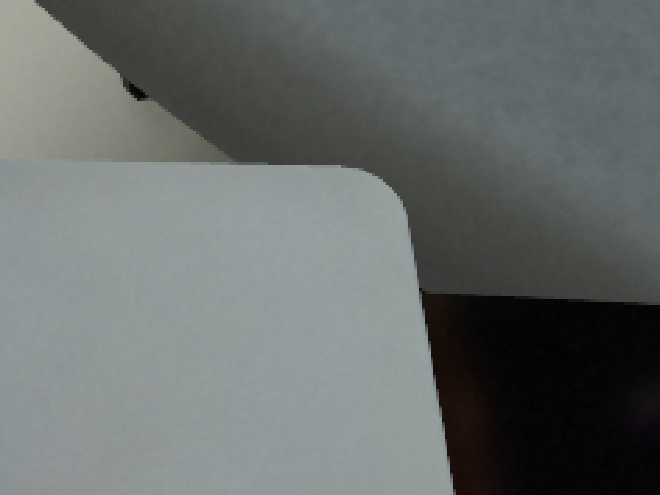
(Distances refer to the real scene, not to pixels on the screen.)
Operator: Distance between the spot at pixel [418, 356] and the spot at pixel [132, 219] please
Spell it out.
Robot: Thirty-nine millimetres.
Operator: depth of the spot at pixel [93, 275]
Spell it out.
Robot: Two hundred three millimetres.
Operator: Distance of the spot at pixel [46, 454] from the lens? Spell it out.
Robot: One hundred eighty-eight millimetres.
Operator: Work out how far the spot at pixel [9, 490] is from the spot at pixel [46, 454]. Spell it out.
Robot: Six millimetres.
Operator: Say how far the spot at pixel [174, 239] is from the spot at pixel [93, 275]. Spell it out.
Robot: Eleven millimetres.
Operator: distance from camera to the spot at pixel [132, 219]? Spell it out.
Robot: Two hundred eight millimetres.
